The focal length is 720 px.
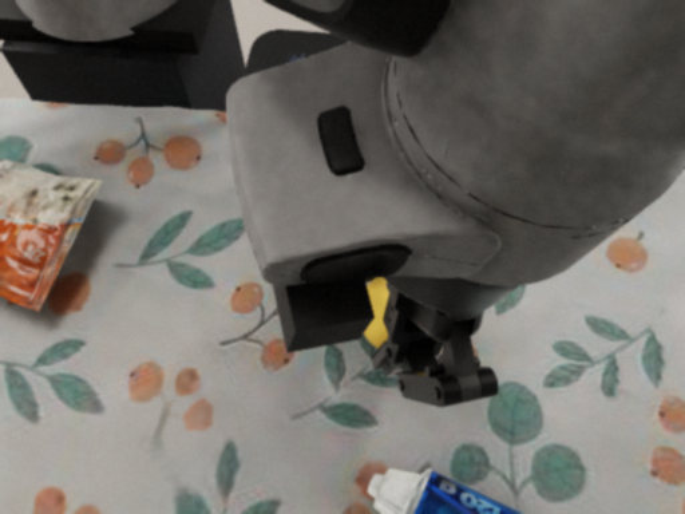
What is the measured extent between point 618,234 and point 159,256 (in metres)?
0.290

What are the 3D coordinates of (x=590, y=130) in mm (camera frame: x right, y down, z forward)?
(52, -26, 150)

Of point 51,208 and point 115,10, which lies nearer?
point 51,208

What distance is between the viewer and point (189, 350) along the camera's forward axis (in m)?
0.426

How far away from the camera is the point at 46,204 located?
0.451 meters

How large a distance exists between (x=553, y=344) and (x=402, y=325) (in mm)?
139

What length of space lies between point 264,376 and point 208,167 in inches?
6.17

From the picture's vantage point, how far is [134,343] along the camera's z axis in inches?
16.91

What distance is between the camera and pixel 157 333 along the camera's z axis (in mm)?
432

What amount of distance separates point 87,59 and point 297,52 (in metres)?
0.771

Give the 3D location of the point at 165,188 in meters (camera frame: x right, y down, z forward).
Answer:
(-0.119, -0.046, 0.481)

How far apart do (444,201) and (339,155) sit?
3.3 cm

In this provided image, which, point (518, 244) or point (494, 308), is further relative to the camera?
point (494, 308)

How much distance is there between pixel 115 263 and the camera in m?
0.454

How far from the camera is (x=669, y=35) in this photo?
123 mm

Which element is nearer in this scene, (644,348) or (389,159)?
(389,159)

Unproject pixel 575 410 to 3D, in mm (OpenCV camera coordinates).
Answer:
(131, 86, 401)

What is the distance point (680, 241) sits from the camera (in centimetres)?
44.7

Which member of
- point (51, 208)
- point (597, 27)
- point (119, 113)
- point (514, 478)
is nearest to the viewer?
point (597, 27)

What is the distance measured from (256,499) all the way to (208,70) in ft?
1.235

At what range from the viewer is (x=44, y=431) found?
408 mm

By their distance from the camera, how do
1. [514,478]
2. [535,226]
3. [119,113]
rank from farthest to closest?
[119,113] > [514,478] > [535,226]

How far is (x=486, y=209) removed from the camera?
0.622 ft
